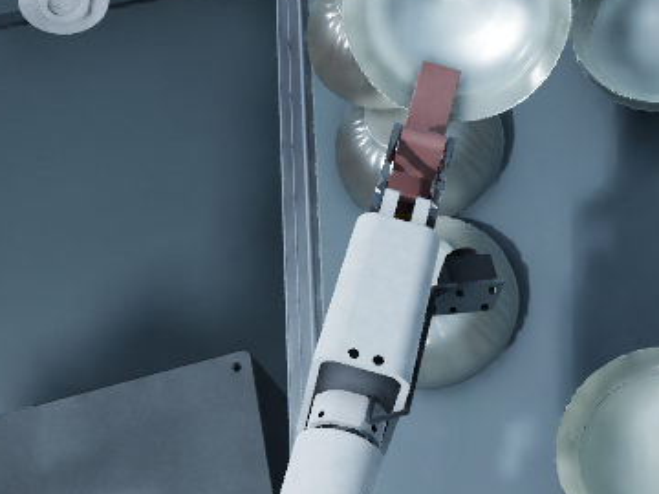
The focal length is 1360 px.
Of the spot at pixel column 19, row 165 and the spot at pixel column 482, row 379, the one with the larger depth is the spot at pixel column 19, row 165.
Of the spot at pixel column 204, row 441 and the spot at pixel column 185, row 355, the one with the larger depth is the spot at pixel column 185, row 355.
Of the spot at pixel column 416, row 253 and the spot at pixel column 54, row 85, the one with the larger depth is the spot at pixel column 54, row 85.
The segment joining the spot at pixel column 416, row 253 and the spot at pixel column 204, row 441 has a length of 1.02 m.
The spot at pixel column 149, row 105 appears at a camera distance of 2.31 m.
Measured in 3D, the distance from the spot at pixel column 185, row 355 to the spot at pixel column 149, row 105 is 0.47 m.
